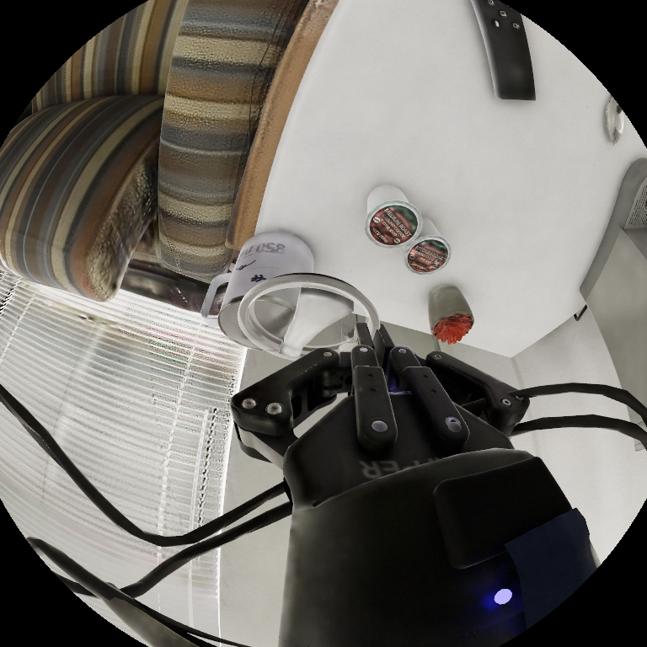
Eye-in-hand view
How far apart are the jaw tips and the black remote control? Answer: 23.0 centimeters
